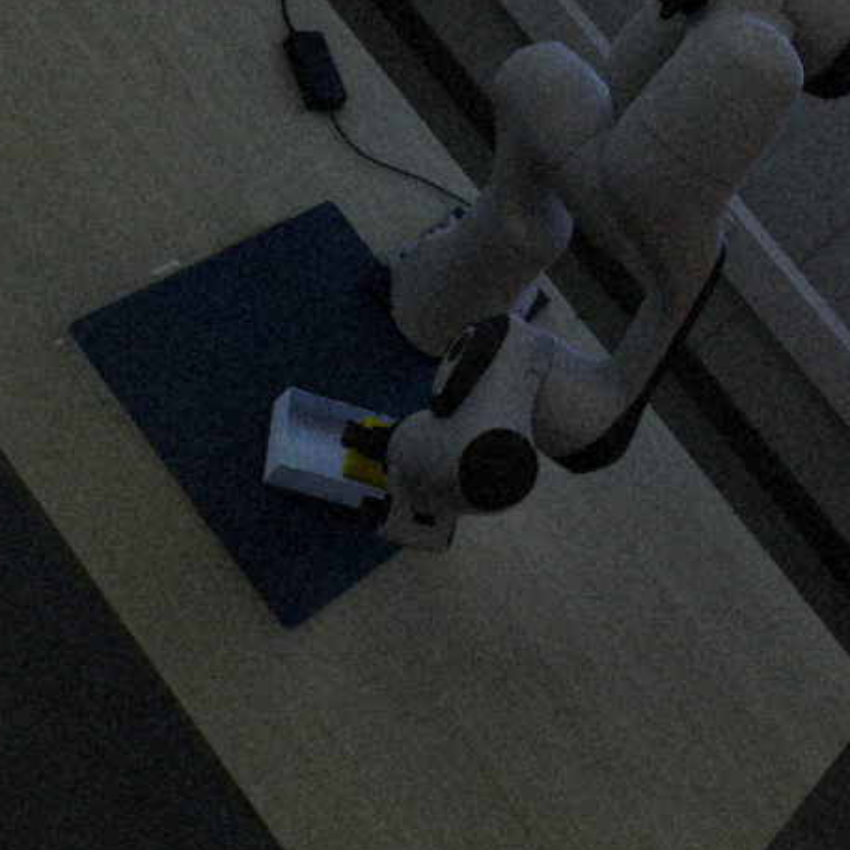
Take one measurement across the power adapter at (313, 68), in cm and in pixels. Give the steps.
Real span ≈ 11.5 cm
Edge pixels: (298, 30), (330, 109)
Apparent span = √((330 - 298)² + (109 - 30)²) = 85 px
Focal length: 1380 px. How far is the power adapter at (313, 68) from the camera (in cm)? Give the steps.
Depth = focal length · real span / apparent span = 1380 · 11.5 / 85 = 186.7 cm
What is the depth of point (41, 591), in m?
2.06
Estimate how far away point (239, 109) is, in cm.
171.1
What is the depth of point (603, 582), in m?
1.60
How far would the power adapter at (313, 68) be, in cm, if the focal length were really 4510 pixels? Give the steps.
Depth = focal length · real span / apparent span = 4510 · 11.5 / 85 = 610.2 cm
